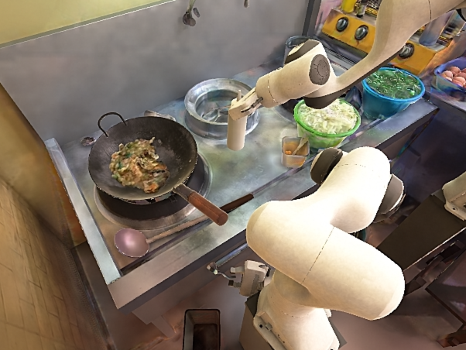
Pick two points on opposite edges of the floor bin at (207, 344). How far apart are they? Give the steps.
Actual size ≈ 16.0 cm
Opposite edges: (183, 333), (220, 333)
Apparent size = 220 − 183 = 37 px
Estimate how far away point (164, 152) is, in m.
1.015
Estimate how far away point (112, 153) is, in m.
0.974
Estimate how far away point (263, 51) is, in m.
1.398
